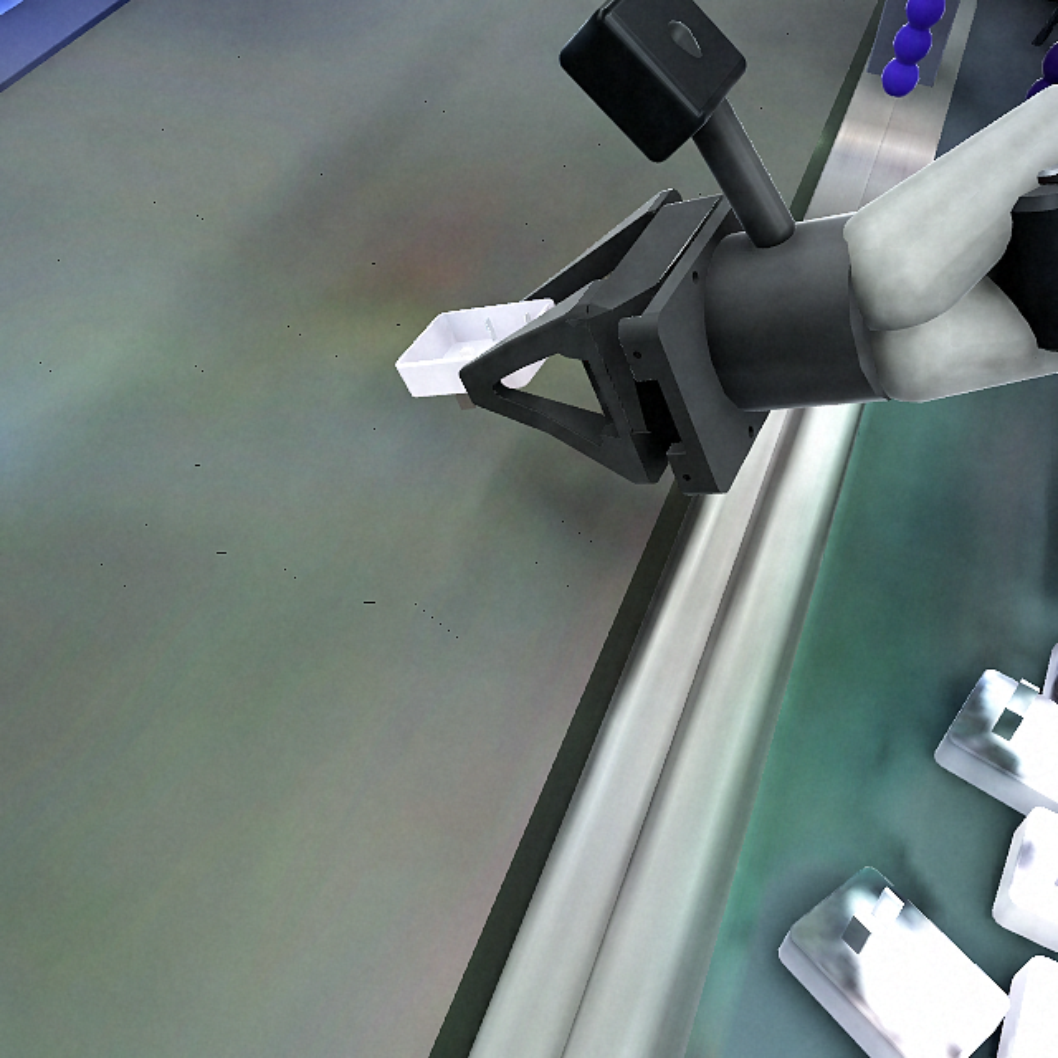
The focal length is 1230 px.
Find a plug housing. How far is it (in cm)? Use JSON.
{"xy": [867, 941], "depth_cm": 34.1}
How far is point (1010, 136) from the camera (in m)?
0.335
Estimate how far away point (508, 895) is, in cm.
37.3
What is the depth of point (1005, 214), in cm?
33.6
